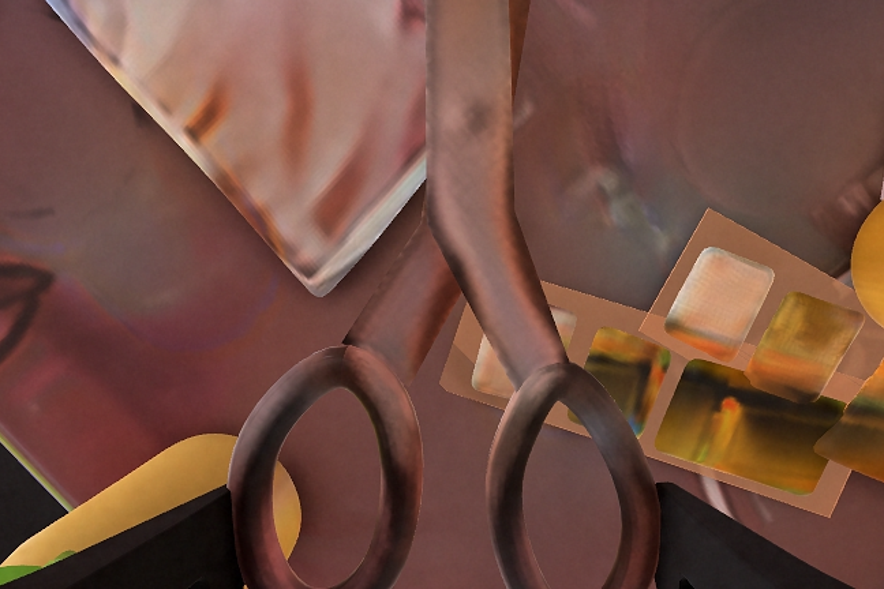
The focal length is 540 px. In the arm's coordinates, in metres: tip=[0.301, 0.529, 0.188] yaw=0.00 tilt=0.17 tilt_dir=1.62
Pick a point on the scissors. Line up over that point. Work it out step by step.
Scissors: pixel (471, 48)
Spot straight below the gripper: (477, 342)
Offset right in the image ≈ 0.005 m
Offset up in the image ≈ 0.074 m
Image right, in the arm's axes = (cos(yaw), sin(yaw)) = (cos(0.00), sin(0.00)) = (1.000, 0.000)
Image up, in the arm's axes = (-sin(yaw), cos(yaw)) = (0.000, 1.000)
Move = offset right × image right + offset up × image up = 0.005 × (1.000, 0.000) + 0.074 × (0.000, 1.000) = (0.005, 0.074) m
Goal = tip + move = (0.301, 0.529) + (0.005, 0.074) = (0.306, 0.603) m
Distance to move = √(0.005² + 0.074²) = 0.074 m
Lined up before the move (within 0.02 m)? 0.074 ≥ 0.02, so no
